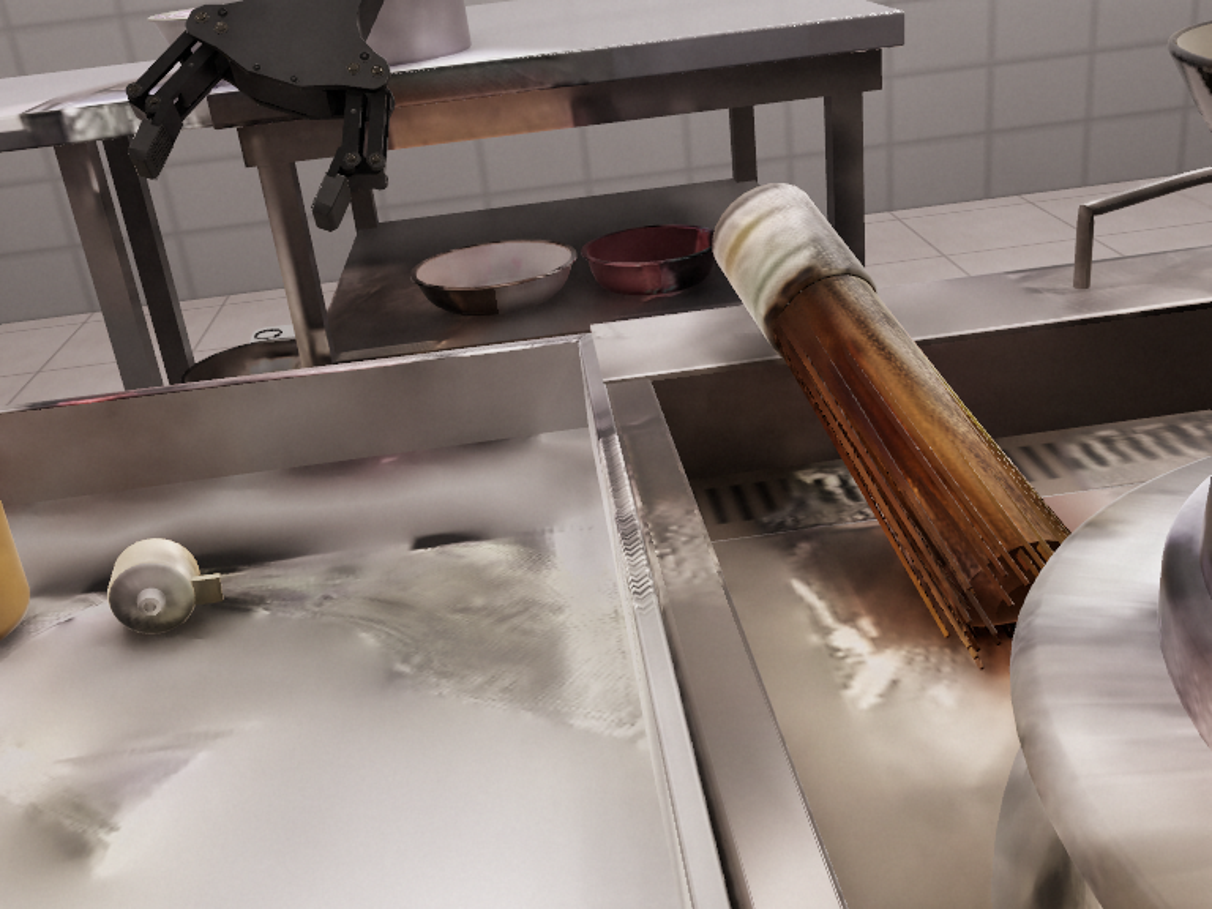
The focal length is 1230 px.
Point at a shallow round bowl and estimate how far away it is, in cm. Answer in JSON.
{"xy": [535, 281], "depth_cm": 163.9}
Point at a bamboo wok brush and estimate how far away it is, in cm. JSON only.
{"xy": [947, 472], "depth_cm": 48.1}
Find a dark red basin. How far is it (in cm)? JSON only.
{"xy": [620, 256], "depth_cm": 179.9}
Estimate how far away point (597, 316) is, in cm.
161.9
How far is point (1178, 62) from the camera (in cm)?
28.2
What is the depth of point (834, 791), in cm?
41.3
